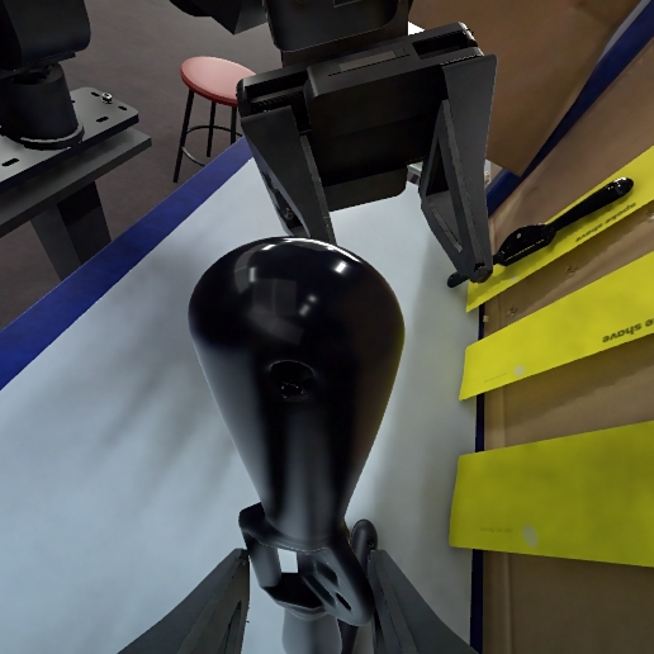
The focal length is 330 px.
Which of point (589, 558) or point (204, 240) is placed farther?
point (204, 240)

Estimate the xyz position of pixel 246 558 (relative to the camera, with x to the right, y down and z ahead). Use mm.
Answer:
(-24, 66, 102)

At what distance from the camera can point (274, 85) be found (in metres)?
0.131

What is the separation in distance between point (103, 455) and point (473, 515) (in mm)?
283

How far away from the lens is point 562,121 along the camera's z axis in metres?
0.447

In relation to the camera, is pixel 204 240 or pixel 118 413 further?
pixel 204 240

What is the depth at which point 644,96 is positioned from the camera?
0.339 m

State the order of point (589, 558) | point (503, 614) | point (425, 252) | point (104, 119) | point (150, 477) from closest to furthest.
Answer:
point (589, 558), point (150, 477), point (503, 614), point (104, 119), point (425, 252)

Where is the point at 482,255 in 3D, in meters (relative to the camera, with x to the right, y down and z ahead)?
(0.056, -0.027, 0.117)

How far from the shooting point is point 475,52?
116mm

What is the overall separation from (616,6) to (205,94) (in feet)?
3.612

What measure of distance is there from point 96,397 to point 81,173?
0.823 ft

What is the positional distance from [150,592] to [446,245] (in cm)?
26.5

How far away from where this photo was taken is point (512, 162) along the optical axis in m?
0.499

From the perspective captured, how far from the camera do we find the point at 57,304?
28.4cm

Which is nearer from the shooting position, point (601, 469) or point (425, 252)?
point (601, 469)

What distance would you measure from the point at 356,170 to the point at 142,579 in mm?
274

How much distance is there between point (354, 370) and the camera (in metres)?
0.036

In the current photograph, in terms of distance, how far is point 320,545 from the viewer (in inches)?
3.16

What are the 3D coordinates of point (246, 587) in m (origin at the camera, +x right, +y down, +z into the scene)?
(-0.023, 0.074, 0.101)

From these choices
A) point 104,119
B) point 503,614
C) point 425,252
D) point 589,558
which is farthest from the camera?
point 425,252

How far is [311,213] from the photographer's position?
0.118m

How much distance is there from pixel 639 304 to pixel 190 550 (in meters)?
0.358
